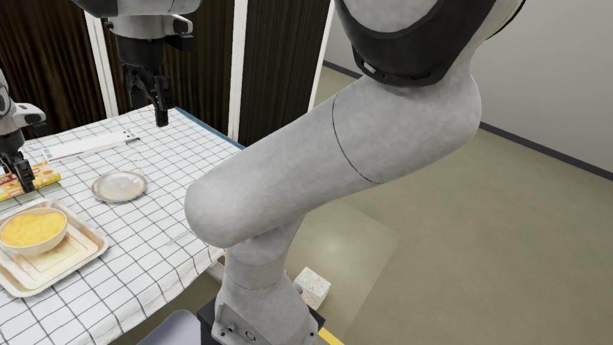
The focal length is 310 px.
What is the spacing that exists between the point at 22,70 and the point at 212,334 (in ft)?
4.26

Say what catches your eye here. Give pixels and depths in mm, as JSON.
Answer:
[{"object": "metal plate", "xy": [106, 189], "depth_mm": 869}, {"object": "long flat white slab", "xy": [110, 139], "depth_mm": 1028}, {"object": "yellow box", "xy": [41, 179], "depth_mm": 797}]

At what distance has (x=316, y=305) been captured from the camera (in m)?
1.46

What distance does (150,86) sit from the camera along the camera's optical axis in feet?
1.87

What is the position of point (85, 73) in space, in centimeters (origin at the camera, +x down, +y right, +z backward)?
(-38.4, -86.0, -121.7)

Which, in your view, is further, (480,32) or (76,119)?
(76,119)

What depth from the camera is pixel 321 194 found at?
0.35 meters

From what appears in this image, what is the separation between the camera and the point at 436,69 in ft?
0.67

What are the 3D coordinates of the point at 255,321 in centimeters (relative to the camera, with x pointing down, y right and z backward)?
(26.3, -9.1, -55.2)

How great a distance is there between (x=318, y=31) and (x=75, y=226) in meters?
1.02

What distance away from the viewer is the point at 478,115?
0.26m

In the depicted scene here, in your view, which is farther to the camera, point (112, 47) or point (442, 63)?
point (112, 47)

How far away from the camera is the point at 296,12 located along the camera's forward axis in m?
1.19

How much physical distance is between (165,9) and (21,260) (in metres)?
0.62

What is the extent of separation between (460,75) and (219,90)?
4.166 ft

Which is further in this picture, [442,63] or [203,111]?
[203,111]

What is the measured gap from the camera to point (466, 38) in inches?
7.39

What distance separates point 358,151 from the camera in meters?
0.28
